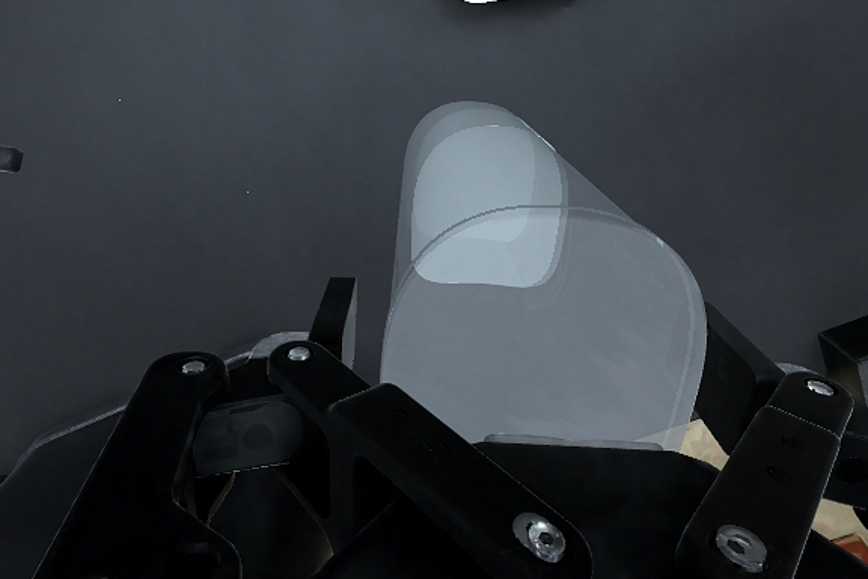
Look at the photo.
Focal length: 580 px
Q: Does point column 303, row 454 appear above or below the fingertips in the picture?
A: below
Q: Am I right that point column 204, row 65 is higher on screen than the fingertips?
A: yes
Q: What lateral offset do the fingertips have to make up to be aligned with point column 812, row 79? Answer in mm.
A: 183 right
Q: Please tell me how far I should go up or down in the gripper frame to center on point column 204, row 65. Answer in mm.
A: 53 up
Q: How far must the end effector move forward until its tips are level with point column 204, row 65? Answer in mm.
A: 176
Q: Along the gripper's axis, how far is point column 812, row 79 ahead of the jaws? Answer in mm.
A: 174
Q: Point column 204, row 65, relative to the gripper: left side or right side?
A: left
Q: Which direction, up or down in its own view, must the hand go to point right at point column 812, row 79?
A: up
